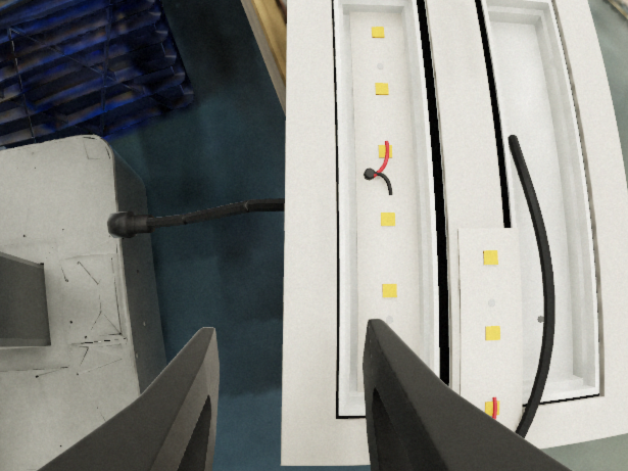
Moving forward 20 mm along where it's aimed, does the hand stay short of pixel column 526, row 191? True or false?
True.
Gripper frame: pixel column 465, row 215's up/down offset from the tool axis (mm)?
up by 12
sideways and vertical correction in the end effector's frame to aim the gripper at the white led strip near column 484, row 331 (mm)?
right by 51, down by 10
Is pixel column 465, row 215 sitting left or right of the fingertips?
right
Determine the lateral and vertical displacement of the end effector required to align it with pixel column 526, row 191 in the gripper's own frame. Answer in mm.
right by 65, up by 18
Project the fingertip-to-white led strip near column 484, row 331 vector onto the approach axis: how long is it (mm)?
14
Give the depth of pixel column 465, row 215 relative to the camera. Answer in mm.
140
